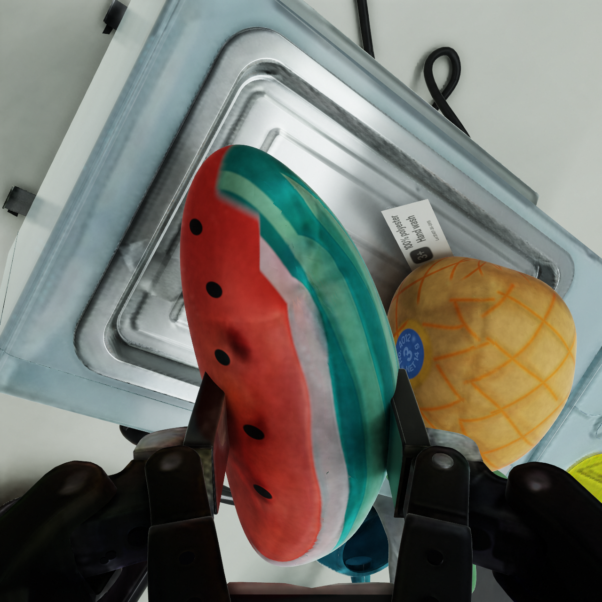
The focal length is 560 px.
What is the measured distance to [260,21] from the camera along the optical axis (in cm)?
20.1

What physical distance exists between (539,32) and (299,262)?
0.473m

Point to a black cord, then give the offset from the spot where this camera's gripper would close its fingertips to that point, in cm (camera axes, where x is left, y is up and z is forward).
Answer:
[440, 101], offset (-11.0, 18.6, 27.4)

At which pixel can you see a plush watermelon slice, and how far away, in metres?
(296, 373), 0.134 metres

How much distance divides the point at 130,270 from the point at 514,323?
15.3 centimetres

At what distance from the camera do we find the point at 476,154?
0.285m

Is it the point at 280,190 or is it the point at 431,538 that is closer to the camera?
the point at 431,538

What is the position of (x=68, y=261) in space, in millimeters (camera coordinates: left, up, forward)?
(86, 15, 205)

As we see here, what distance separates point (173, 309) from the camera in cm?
23.7

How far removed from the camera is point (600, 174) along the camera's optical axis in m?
0.579

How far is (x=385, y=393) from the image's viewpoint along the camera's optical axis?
142 mm

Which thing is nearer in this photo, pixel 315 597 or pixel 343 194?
pixel 315 597

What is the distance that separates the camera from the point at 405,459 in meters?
0.128

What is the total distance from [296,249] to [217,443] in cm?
5.1

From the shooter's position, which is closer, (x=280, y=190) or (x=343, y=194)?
(x=280, y=190)

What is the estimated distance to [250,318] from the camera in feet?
0.444

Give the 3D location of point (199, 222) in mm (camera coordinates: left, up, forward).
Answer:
(26, 20, 143)

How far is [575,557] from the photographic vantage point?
3.89 inches

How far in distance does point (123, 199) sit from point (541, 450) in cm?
29.9
